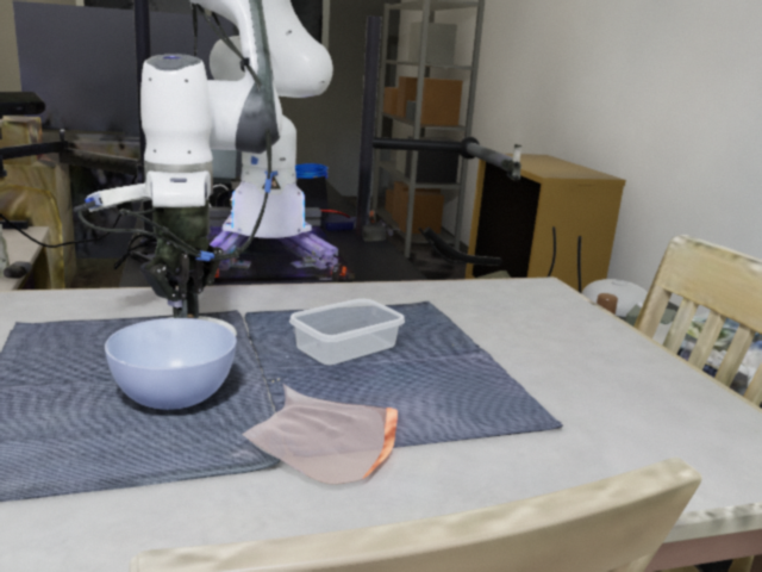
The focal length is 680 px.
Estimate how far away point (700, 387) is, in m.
0.965
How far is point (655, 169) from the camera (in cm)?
241.9
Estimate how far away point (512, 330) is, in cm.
112.6
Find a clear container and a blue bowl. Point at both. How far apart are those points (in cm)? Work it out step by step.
Clear container: at (350, 340), depth ≈ 95.0 cm
Blue bowl: at (203, 358), depth ≈ 88.1 cm
Gap across the image ≈ 18.8 cm
Depth gap = 95.0 − 88.1 = 6.9 cm
Distance = √(gap across the image² + depth gap²) = √(18.8² + 6.9²) = 20.0 cm
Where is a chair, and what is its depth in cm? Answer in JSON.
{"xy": [741, 297], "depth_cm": 110.6}
